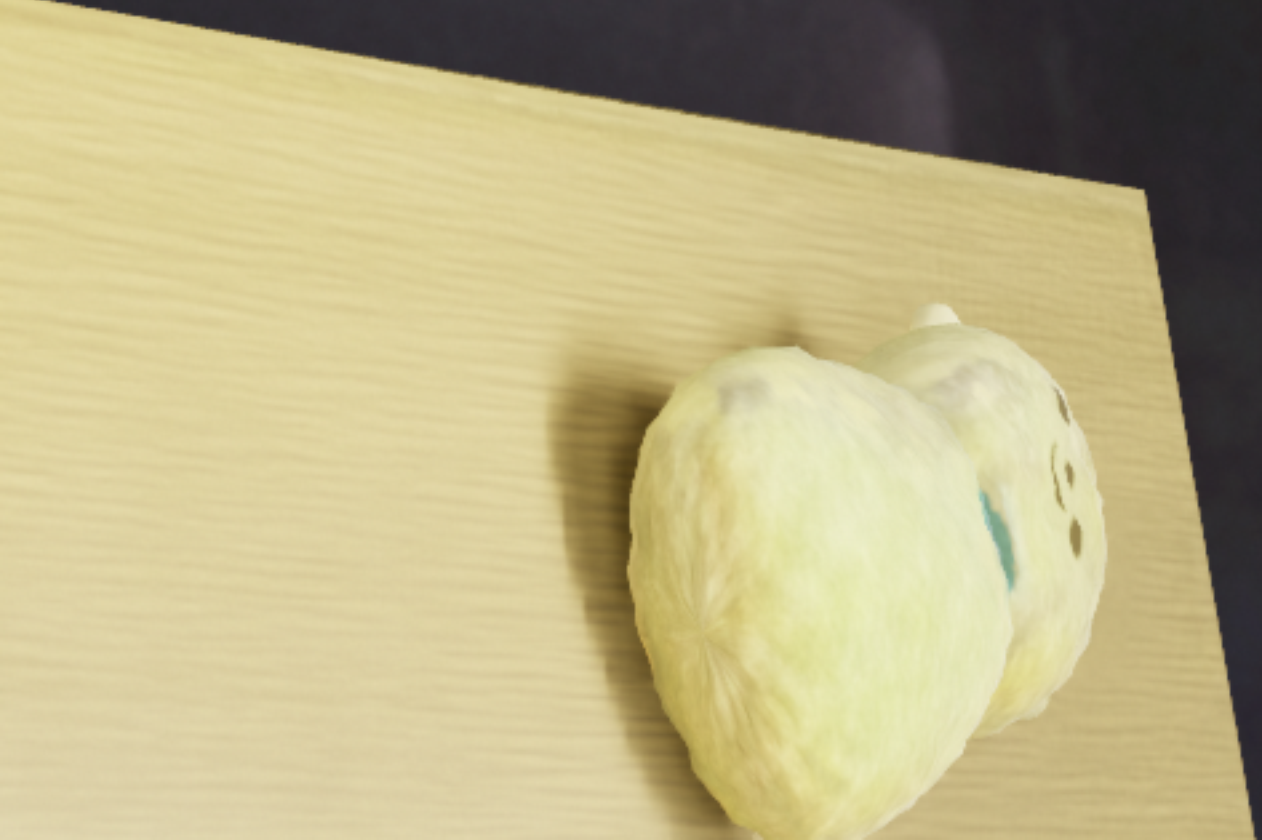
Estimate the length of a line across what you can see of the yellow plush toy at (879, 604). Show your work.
True size ~ 13.0 cm
Edges: (819, 360), (925, 791)
Apparent size = sqrt((925 - 819)**2 + (791 - 360)**2) = 444 px
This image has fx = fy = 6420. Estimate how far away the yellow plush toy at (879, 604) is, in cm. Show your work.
Depth = focal length * true size / apparent size = 6420 * 13.0 / 444 = 188.0 cm
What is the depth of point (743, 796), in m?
1.856
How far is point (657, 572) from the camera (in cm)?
184.9
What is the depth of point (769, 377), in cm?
184.6
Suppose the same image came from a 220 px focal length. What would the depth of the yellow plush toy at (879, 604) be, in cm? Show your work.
Depth = focal length * true size / apparent size = 220 * 13.0 / 444 = 6.4 cm
